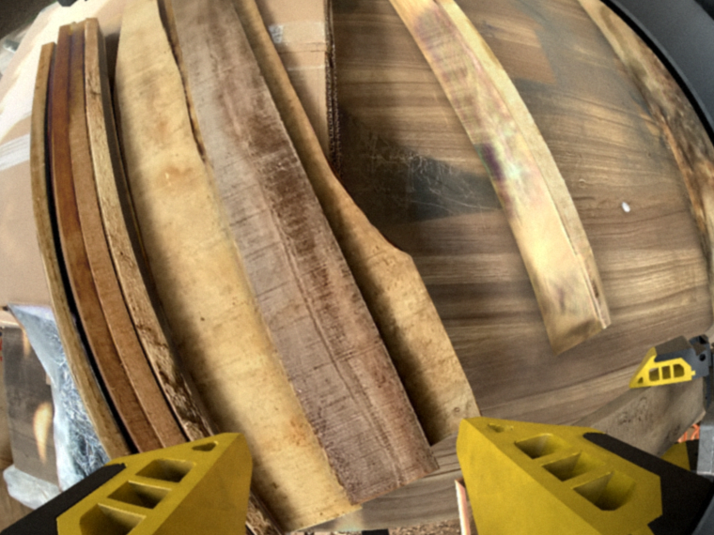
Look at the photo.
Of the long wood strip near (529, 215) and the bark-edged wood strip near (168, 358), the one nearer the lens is the bark-edged wood strip.
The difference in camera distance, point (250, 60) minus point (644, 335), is -11.1 cm.
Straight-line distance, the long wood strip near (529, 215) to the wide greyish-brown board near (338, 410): 29.0 cm.
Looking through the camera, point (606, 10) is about 46.6 cm away.
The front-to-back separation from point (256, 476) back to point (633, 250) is 18.0 cm.
